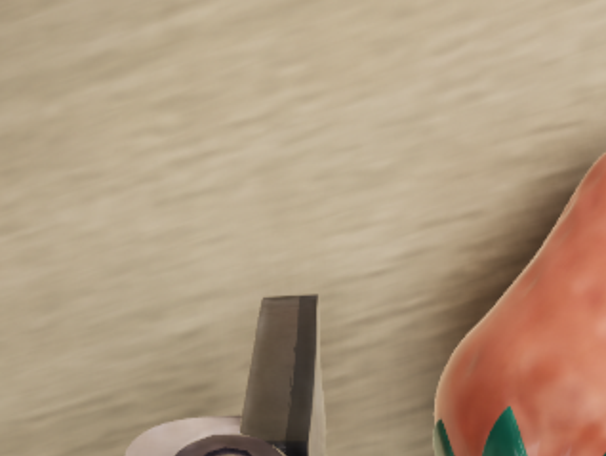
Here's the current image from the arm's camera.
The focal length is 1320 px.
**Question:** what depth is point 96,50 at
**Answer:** 17.0 cm

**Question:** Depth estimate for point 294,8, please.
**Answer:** 16.6 cm

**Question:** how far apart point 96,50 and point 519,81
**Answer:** 5.4 cm

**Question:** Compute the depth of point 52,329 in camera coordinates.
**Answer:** 18.5 cm

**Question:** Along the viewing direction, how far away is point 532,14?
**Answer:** 16.5 cm

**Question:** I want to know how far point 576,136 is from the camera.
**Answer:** 17.1 cm

